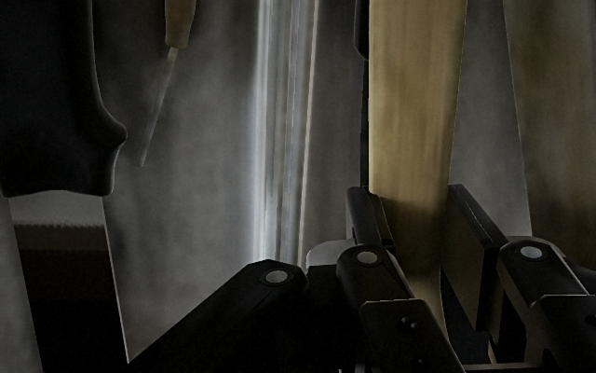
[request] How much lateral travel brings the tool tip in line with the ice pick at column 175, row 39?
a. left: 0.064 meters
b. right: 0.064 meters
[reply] a. left: 0.064 meters
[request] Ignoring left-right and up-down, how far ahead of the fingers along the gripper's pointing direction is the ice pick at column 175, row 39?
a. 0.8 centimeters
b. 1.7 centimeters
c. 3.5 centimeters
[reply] c. 3.5 centimeters
